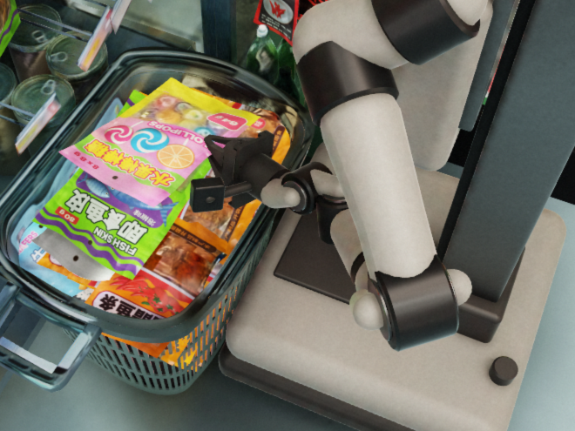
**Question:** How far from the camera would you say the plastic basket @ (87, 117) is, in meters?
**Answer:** 1.41 metres.

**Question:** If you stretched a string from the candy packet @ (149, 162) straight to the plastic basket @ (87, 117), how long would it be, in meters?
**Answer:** 0.23 metres.

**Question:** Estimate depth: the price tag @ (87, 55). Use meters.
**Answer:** 1.34 metres.

